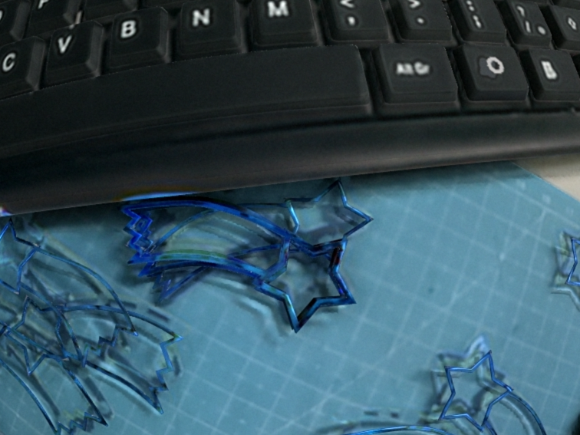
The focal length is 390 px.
Q: What depth does the camera see the shooting star located at x=83, y=360 at, in mm?
A: 74 millimetres.
Q: How far does the spot at x=528, y=246 lie from the point of view of this shot, in mm?
A: 95 millimetres.
Q: The spot at x=119, y=303 and the shooting star located at x=83, y=360: distance, in mm?
A: 16 millimetres.
